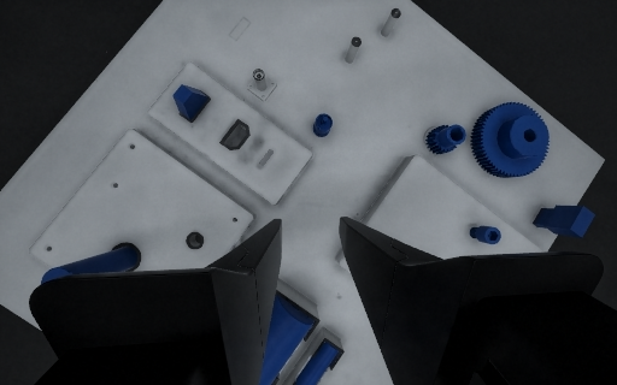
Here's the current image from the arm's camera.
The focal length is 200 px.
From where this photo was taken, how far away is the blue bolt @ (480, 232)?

0.149 m or so.

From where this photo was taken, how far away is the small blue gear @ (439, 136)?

0.161 m or so.

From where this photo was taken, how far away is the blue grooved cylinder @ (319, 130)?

0.153 m or so.

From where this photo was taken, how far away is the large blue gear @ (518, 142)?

0.157 m or so.

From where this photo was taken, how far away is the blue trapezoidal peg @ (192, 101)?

0.139 m or so.

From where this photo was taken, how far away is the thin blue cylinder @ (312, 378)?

0.147 m or so.

